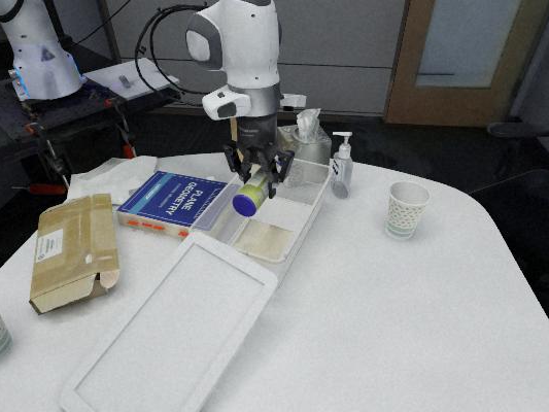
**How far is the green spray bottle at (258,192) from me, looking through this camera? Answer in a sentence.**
The estimated depth of the green spray bottle at (258,192) from the camera is 69.3 cm.

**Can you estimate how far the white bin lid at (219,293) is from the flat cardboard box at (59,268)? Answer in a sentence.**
As the crow flies, the flat cardboard box at (59,268) to the white bin lid at (219,293) is 33.4 cm.

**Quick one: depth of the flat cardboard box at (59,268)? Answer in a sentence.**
The distance from the camera to the flat cardboard box at (59,268) comes out to 70.8 cm.

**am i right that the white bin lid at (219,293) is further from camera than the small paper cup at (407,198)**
No.

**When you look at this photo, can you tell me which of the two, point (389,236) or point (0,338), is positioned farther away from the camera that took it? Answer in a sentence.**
Comparing point (0,338) and point (389,236), the more distant object is point (389,236).

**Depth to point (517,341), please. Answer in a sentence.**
The z-distance from the camera to point (517,341) is 64.6 cm.

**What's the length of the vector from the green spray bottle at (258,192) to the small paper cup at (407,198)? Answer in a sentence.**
Measured point to point, the green spray bottle at (258,192) and the small paper cup at (407,198) are 36.8 cm apart.

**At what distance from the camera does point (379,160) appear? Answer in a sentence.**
The depth of point (379,160) is 243.8 cm.

